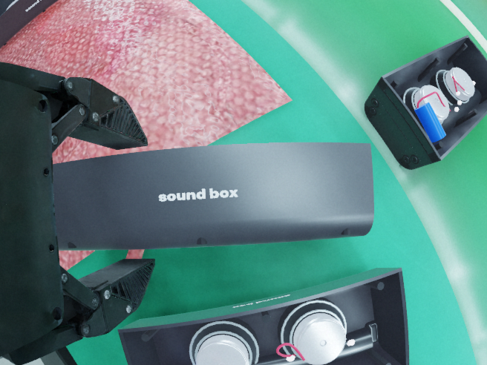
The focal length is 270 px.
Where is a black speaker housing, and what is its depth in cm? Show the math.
Position in the image: (183, 216)
Opposite edges: (211, 145), (216, 246)
Span in the image = √((216 - 211)² + (246 - 145)²) = 101 px
Actual span ≈ 6.0 cm
Depth = focal length × actual span / span in the image = 270 × 6.0 / 101 = 16.0 cm
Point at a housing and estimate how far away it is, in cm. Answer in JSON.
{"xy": [462, 89], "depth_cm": 21.2}
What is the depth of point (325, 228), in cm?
15.7
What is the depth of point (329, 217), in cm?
15.4
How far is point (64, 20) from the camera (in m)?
0.278
